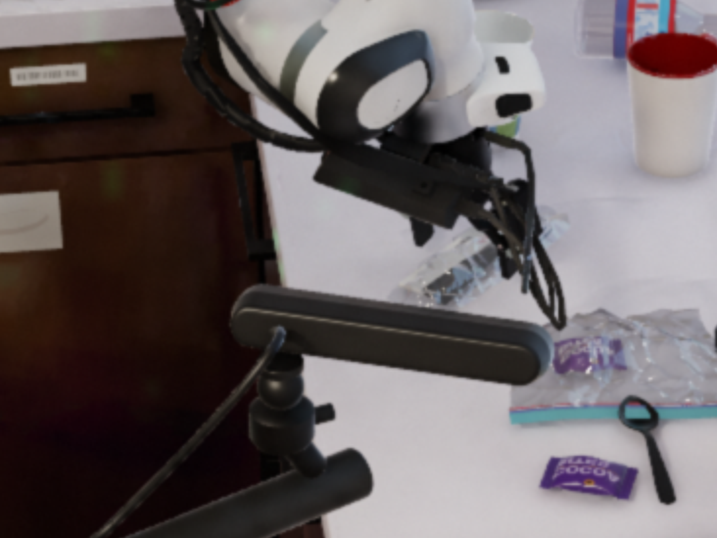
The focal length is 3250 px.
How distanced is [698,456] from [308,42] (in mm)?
444

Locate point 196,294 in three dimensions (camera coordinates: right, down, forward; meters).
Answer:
(-0.171, 0.027, 3.445)

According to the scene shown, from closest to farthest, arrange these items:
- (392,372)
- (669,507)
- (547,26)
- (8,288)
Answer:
(669,507), (392,372), (547,26), (8,288)

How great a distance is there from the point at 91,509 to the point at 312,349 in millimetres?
1869

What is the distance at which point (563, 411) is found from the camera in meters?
2.586

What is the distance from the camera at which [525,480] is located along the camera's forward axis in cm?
251.8

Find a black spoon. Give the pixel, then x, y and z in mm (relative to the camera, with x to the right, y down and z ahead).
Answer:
(663, 492), at (234, 171, 2494)

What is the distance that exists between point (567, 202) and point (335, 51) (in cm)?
44.1

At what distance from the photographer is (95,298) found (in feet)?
11.265

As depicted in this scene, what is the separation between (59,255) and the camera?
11.161 ft

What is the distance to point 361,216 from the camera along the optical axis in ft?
9.420

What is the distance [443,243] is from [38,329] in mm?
749

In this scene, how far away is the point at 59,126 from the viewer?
332.3cm

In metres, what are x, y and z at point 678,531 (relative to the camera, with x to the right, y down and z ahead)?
(0.242, 0.198, 2.458)

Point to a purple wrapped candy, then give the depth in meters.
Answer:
(602, 472), 2.496 meters

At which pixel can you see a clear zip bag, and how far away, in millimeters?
(621, 366), 2623 millimeters

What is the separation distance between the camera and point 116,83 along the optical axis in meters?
3.305

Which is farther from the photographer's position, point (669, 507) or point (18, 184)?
point (18, 184)

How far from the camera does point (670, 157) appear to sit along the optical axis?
9.526 feet

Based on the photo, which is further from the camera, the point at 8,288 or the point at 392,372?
the point at 8,288
